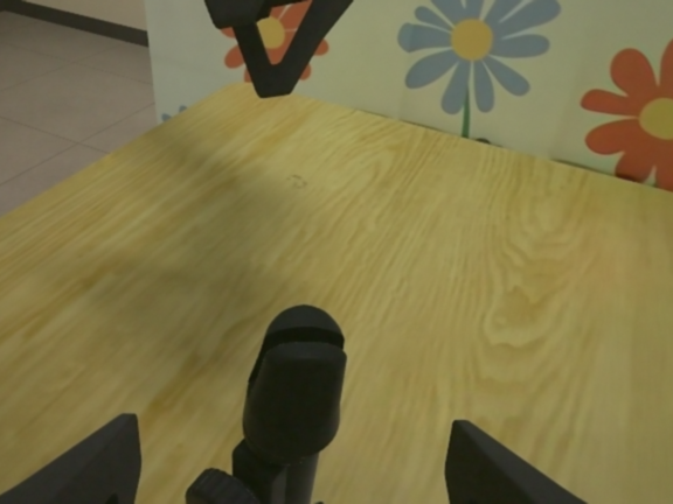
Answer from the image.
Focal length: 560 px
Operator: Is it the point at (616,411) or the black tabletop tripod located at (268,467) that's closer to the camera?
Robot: The black tabletop tripod located at (268,467) is closest.
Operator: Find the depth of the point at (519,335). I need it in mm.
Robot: 412 millimeters or so.
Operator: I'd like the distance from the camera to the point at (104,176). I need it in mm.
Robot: It's roughly 523 millimeters from the lens.
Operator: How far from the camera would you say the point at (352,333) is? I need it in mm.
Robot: The depth is 396 millimeters.
